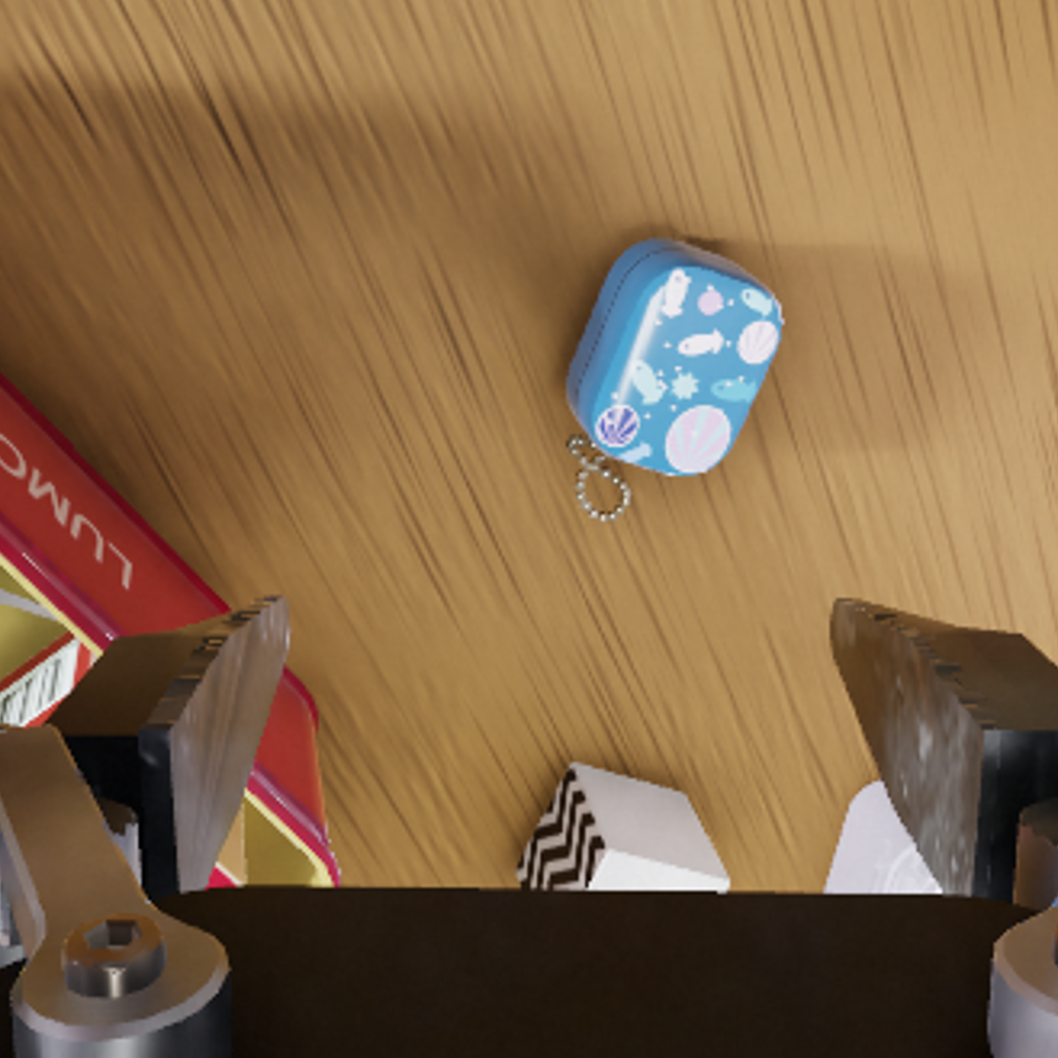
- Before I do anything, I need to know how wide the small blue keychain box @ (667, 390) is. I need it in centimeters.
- 3.4 cm.
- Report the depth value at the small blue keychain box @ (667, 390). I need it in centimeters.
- 25.5 cm.
